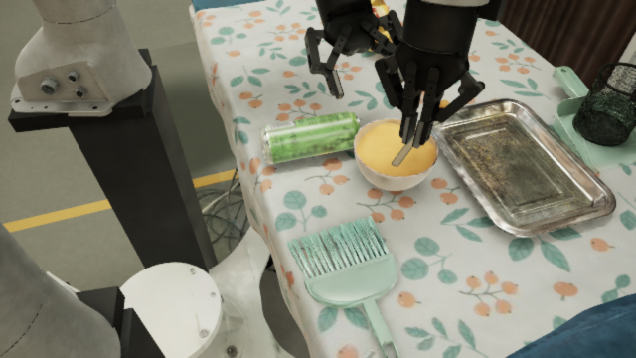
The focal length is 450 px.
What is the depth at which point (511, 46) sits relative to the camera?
0.900 meters

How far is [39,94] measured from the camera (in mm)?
724

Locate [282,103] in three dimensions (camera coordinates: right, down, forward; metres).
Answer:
(-0.061, -0.129, 0.779)

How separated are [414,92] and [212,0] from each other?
686mm

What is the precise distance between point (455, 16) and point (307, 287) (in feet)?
1.105

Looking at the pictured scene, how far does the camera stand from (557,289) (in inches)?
21.25

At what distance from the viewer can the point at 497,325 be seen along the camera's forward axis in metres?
0.514

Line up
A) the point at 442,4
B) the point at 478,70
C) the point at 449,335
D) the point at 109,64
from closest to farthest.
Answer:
the point at 442,4
the point at 449,335
the point at 109,64
the point at 478,70

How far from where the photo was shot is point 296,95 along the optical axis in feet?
2.605

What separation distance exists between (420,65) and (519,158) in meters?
0.284

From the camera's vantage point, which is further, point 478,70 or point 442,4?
point 478,70

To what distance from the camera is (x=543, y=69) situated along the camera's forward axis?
0.848m

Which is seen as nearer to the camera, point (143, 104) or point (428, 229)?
point (428, 229)

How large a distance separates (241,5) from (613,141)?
0.770 m

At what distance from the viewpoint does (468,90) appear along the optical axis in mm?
486

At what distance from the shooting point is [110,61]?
704 mm

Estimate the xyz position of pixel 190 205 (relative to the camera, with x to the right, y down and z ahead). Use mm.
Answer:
(-289, 60, 1026)
